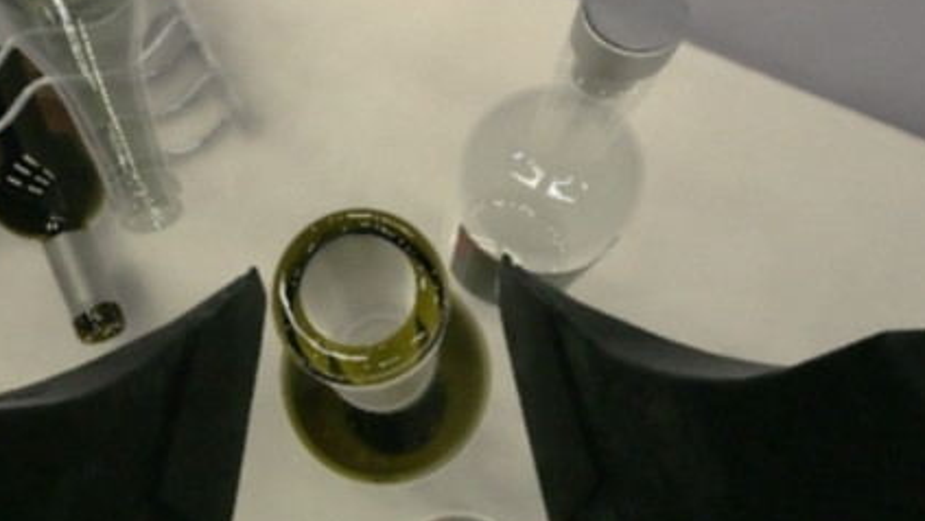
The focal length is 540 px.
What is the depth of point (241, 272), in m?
0.389
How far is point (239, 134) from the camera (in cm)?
43.0
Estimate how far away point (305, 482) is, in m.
0.340
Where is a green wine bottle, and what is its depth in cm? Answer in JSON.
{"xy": [379, 296], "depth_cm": 13.0}
